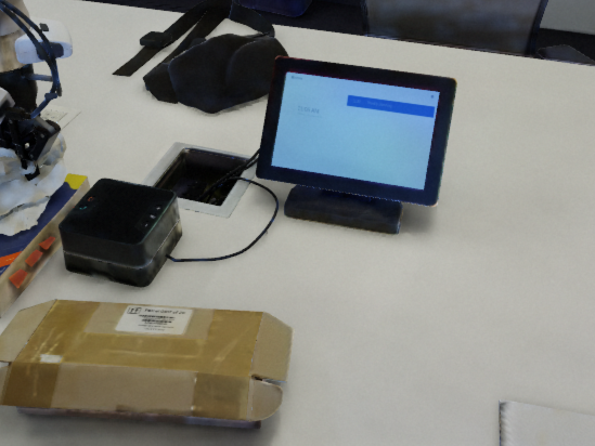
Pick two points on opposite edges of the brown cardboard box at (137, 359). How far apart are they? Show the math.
Actual size ≈ 13.0 cm
Edges: (133, 419), (141, 304)
Apparent size = √((141 - 133)² + (419 - 304)²) = 115 px
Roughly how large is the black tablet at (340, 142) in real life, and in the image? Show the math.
Actual size ≈ 25.8 cm
Edges: (262, 130), (444, 160)
Apparent size = √((444 - 262)² + (160 - 130)²) = 184 px
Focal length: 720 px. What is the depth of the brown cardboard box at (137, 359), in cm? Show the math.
Distance from the camera = focal length × actual size / apparent size = 720 × 13.0 / 115 = 81.4 cm
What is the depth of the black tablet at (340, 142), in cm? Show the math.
Distance from the camera = focal length × actual size / apparent size = 720 × 25.8 / 184 = 101.0 cm
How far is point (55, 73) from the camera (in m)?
0.747
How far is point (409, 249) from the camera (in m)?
0.987
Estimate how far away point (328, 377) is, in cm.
81.0
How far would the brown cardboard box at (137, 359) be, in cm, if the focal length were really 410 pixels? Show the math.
Distance from the camera = focal length × actual size / apparent size = 410 × 13.0 / 115 = 46.3 cm
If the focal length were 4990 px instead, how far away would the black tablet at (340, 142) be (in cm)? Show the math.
Distance from the camera = focal length × actual size / apparent size = 4990 × 25.8 / 184 = 699.7 cm
